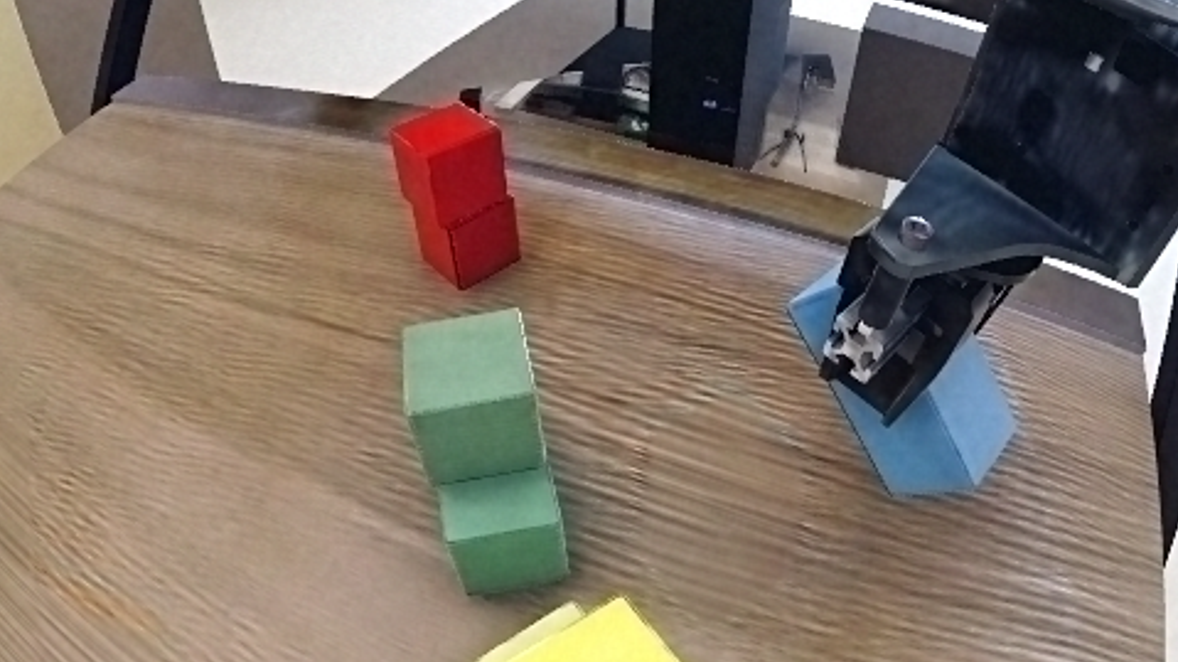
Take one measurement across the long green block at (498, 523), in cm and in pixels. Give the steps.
Physical size ≈ 2.9 cm
Edges: (442, 536), (560, 510)
Size in the image = √((560 − 442)² + (536 − 510)²) = 121 px
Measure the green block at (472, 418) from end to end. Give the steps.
Physical size ≈ 3.9 cm
Edges: (456, 317), (482, 476)
Size in the image = √((482 − 456)² + (476 − 317)²) = 161 px
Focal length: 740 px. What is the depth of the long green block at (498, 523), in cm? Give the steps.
Distance = focal length × physical size / size in the image = 740 × 2.9 / 121 = 17.7 cm
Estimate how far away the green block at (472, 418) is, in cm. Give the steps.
Distance = focal length × physical size / size in the image = 740 × 3.9 / 161 = 17.9 cm
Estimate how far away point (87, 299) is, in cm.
26.3
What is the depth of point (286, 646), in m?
0.17
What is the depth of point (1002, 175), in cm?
12.1
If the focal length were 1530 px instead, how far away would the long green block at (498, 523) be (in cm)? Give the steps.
Distance = focal length × physical size / size in the image = 1530 × 2.9 / 121 = 36.7 cm
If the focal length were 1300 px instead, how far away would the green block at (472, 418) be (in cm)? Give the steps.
Distance = focal length × physical size / size in the image = 1300 × 3.9 / 161 = 31.5 cm
